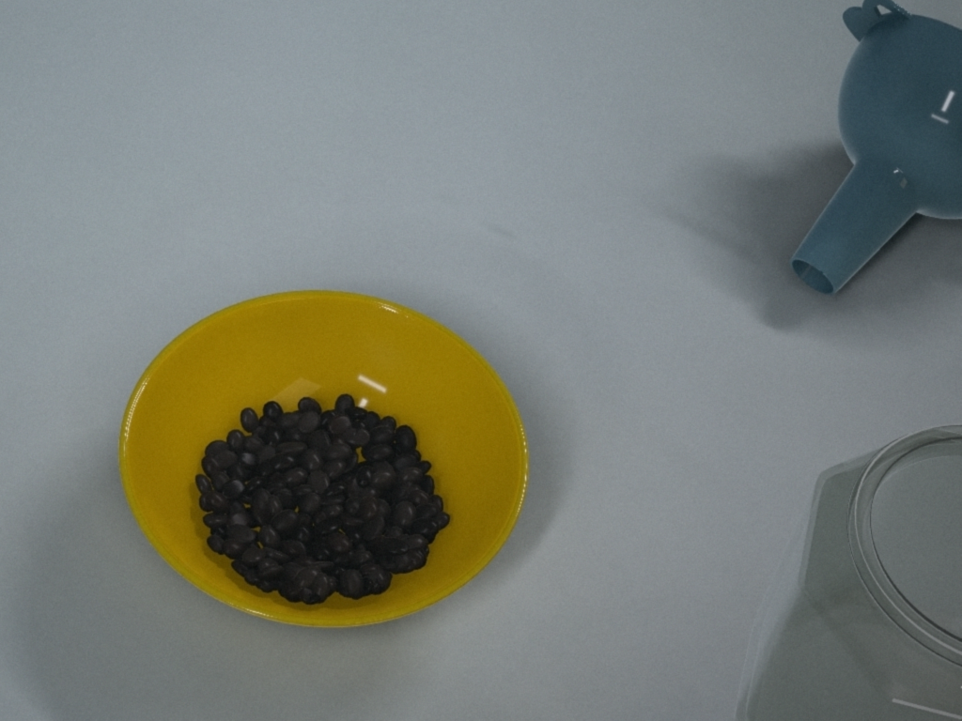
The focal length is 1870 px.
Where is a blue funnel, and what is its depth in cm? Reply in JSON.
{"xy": [907, 86], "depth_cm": 79.2}
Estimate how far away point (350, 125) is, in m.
0.869
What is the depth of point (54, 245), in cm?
81.0
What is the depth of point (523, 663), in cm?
69.8
